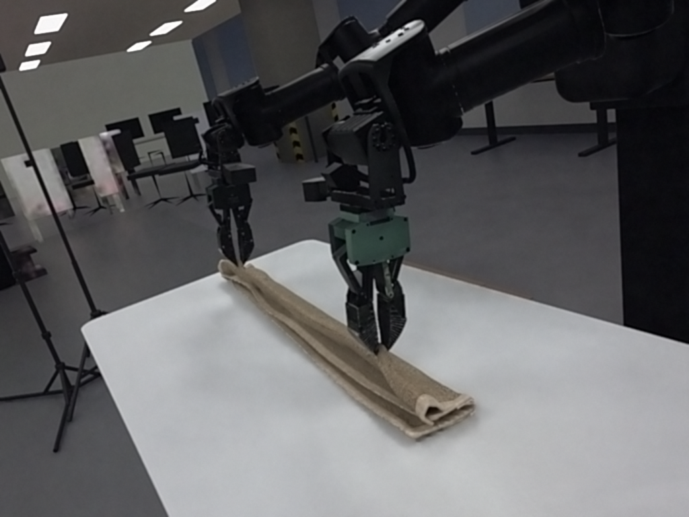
### Answer this for the image: the tripod near column 95, row 315 closer to the camera than the long brown towel near column 422, row 411? Reply YES or NO.
NO

### What is the distance between the tripod near column 95, row 315 and the long brown towel near column 422, row 411, measured point to point? Tell me briefly.
Looks like 2378 mm.

### does the camera sit more than 5000 mm from the spot at pixel column 102, row 412
Reply YES or NO.
NO

### the depth at the spot at pixel column 492, row 365? Tell me briefly.
Looks like 701 mm.

### whats closer to the camera the spot at pixel column 422, row 355 or the spot at pixel column 631, row 128
Tell me briefly.
The spot at pixel column 422, row 355 is closest.

